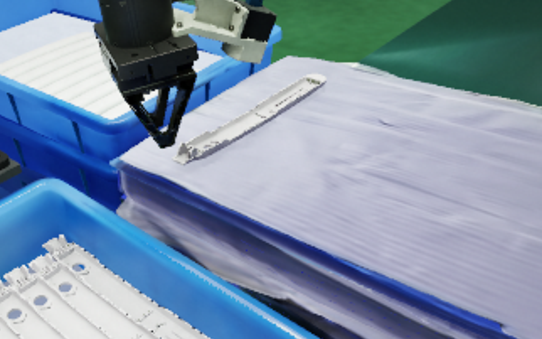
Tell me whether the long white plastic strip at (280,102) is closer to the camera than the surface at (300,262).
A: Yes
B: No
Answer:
B: No
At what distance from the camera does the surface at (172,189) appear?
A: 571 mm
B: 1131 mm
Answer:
A: 571 mm
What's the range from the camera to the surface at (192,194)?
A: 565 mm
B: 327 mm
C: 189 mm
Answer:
A: 565 mm
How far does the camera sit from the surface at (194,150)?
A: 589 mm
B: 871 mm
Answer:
A: 589 mm
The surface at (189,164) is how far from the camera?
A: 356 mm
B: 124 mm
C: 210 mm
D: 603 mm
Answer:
D: 603 mm
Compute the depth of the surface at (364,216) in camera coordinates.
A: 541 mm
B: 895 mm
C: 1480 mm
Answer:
A: 541 mm
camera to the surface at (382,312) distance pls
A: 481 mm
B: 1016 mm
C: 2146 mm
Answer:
A: 481 mm
